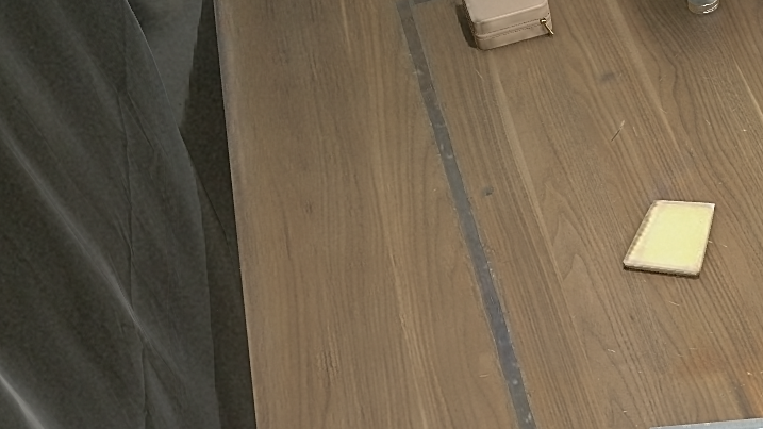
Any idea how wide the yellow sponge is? 0.08 metres
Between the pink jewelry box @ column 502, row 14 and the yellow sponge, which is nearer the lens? The yellow sponge
